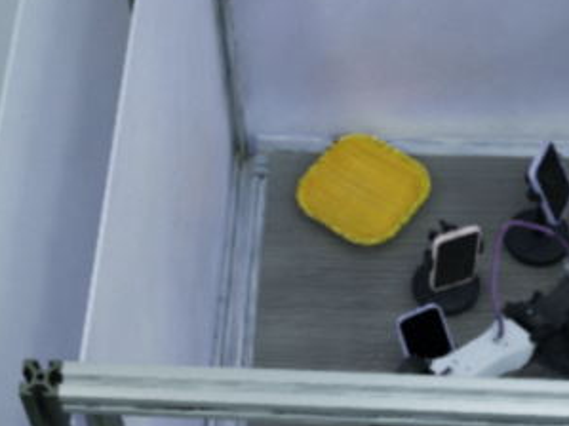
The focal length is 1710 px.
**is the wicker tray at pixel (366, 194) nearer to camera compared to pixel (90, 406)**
no

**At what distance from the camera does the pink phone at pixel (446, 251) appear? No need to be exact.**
approx. 2.7 m

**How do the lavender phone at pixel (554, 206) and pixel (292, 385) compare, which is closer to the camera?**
pixel (292, 385)

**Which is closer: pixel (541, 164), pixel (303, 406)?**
pixel (303, 406)

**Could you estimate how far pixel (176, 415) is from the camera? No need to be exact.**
approx. 1.7 m

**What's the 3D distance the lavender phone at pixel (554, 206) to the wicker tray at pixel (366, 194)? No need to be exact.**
approx. 0.4 m

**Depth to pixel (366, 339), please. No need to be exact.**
approx. 2.8 m

